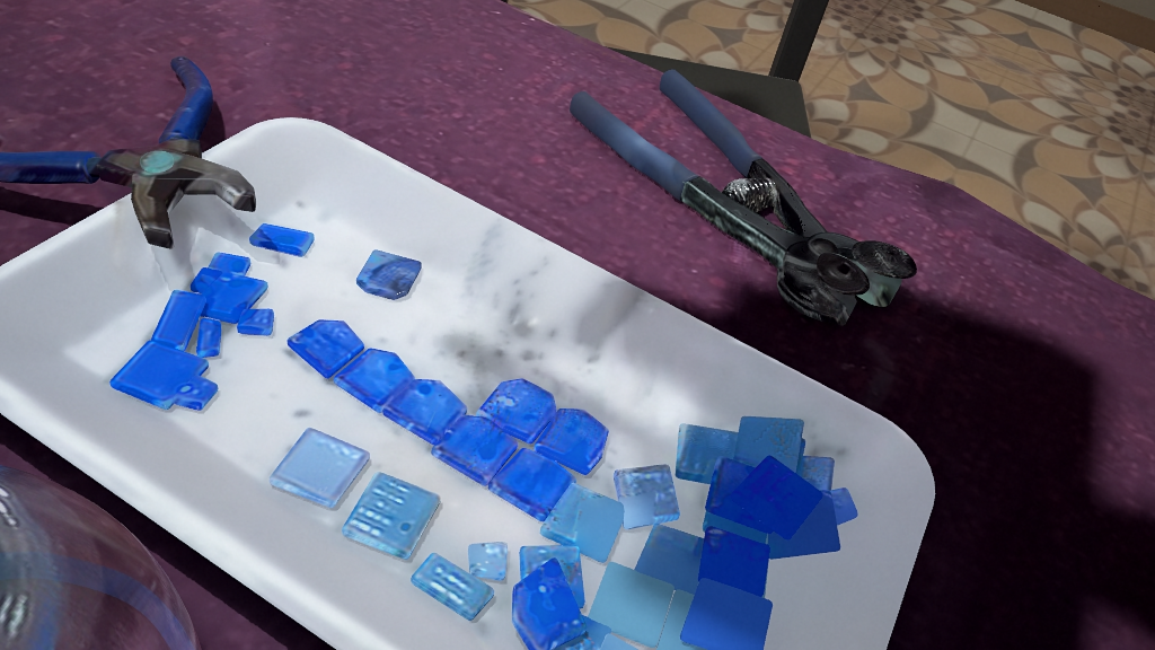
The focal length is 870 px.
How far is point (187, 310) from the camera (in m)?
0.285
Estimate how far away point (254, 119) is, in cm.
37.7
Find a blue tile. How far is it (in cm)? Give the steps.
Pixel: (561, 441)
Opposite edges: (548, 424), (603, 452)
Apparent size = √((603 − 548)² + (452 − 424)²) = 62 px
Actual size ≈ 2.0 cm
Depth = focal length × actual size / apparent size = 870 × 2.0 / 62 = 28.1 cm
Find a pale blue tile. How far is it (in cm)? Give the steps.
Pixel: (317, 471)
Opposite edges: (286, 454), (352, 481)
Apparent size = √((352 − 286)² + (481 − 454)²) = 71 px
Actual size ≈ 2.1 cm
Depth = focal length × actual size / apparent size = 870 × 2.1 / 71 = 25.7 cm
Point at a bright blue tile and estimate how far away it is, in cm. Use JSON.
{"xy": [197, 394], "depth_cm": 26.7}
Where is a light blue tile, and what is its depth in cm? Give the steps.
Pixel: (598, 533)
Opposite edges: (554, 506), (616, 535)
Apparent size = √((616 − 554)² + (535 − 506)²) = 68 px
Actual size ≈ 2.0 cm
Depth = focal length × actual size / apparent size = 870 × 2.0 / 68 = 25.6 cm
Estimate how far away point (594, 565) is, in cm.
25.2
